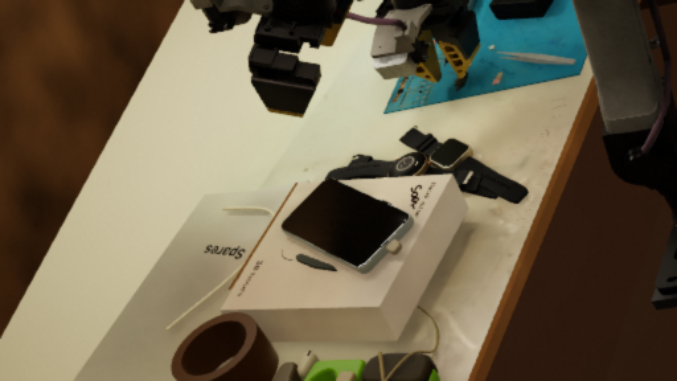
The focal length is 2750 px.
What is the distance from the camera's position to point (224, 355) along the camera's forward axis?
283.1 centimetres

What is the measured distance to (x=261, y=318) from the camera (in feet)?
9.18

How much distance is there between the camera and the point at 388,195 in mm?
2809

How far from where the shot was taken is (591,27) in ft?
8.05

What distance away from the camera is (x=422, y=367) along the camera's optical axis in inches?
103.41

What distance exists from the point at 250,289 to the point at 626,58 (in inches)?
21.28

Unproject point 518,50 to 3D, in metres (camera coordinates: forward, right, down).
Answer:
(2.989, 0.196, -0.152)

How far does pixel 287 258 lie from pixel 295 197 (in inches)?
3.80

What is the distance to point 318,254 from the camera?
280.0 centimetres

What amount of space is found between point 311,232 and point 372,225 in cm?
8.0

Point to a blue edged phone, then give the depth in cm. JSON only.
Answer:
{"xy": [370, 226], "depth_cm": 276.4}

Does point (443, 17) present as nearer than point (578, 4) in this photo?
No

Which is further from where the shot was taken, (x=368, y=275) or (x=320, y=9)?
(x=368, y=275)

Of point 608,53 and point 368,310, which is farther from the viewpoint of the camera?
point 368,310

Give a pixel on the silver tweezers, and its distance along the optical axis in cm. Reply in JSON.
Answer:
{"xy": [566, 61], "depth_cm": 292.0}

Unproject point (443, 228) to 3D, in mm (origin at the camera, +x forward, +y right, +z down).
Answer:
(2764, 106, 38)

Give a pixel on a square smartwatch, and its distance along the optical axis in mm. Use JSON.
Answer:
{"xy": [447, 159], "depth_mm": 2884}

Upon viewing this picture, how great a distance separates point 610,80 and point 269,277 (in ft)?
1.62

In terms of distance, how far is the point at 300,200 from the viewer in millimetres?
2889

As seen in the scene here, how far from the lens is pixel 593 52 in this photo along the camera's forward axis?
2.47 m
